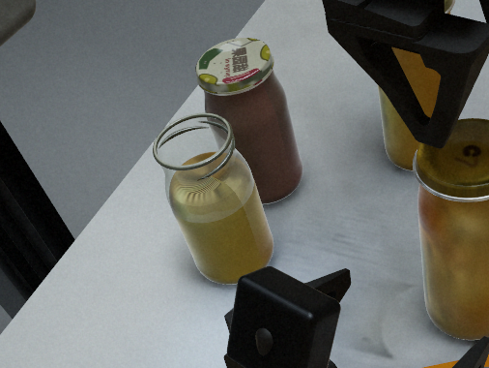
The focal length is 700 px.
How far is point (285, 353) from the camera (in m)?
0.287
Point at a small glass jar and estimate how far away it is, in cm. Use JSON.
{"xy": [207, 153], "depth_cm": 50.1}
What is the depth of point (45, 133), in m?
2.041
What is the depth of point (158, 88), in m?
2.056
